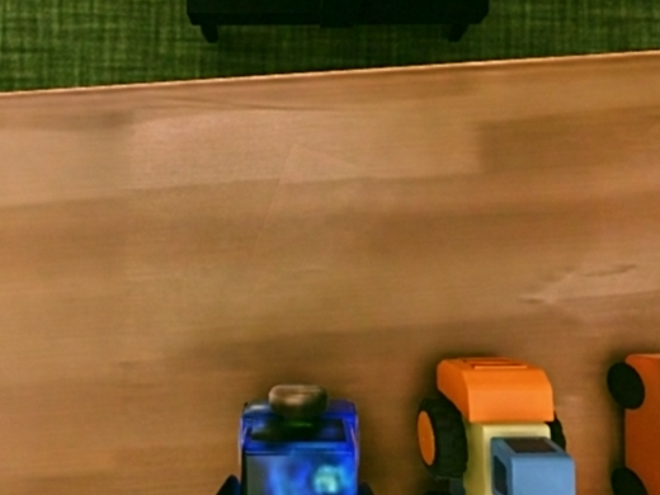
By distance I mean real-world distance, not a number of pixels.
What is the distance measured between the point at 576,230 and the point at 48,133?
10.61 inches

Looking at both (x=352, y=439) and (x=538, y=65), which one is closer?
(x=352, y=439)

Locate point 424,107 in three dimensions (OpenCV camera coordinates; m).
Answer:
(0.046, -0.070, 0.215)

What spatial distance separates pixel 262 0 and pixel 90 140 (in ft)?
1.545

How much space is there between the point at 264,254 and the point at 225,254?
2.0cm

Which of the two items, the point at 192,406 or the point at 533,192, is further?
the point at 533,192

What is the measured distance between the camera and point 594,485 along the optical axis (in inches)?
8.15

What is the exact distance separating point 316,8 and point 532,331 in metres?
0.537

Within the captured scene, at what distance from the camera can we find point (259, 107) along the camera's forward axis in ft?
0.680

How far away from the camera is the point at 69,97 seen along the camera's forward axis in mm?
199

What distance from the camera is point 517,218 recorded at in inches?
8.45

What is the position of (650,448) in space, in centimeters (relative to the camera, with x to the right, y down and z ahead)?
(13.8, 8.9, 18.6)

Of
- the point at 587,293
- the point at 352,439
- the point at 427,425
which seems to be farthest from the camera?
the point at 587,293

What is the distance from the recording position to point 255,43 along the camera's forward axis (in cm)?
68.6

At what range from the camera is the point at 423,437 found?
0.612 ft

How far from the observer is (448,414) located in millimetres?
176

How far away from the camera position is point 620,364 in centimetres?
20.2

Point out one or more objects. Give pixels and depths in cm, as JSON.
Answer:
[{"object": "toy tractor", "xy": [493, 408], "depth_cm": 16.4}]
